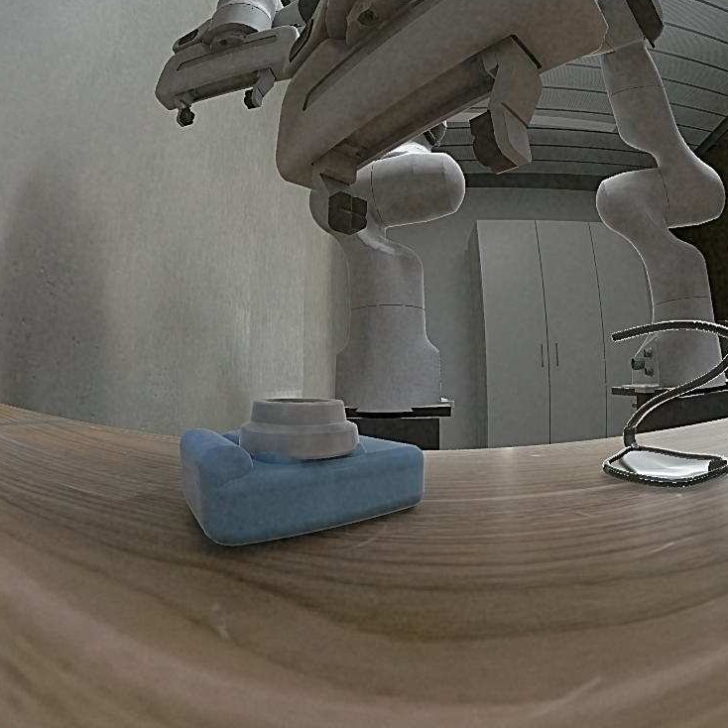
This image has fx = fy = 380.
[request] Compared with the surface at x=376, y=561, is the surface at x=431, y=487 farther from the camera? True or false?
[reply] True
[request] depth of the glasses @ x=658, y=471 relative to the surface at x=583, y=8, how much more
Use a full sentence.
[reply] Relative to the surface at x=583, y=8, the glasses @ x=658, y=471 are further back by 5.4 cm.
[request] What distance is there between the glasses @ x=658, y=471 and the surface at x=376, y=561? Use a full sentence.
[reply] Taking depth into account, the glasses @ x=658, y=471 and the surface at x=376, y=561 are 12.7 cm apart.
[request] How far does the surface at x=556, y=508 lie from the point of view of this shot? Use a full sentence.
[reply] The surface at x=556, y=508 appears at a camera distance of 11.8 cm.
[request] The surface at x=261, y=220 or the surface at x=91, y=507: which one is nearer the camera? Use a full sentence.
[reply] Of the surface at x=261, y=220 and the surface at x=91, y=507, the camera is closer to the surface at x=91, y=507.
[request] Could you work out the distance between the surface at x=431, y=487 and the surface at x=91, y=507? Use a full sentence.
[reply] In the real scene, the surface at x=431, y=487 and the surface at x=91, y=507 are separated by 13.8 cm, point to point.
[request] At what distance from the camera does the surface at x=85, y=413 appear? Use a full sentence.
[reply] The photo places the surface at x=85, y=413 at a depth of 53.7 cm.
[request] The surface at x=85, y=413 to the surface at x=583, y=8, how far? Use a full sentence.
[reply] The distance separating the surface at x=85, y=413 and the surface at x=583, y=8 is roughly 75.0 cm.
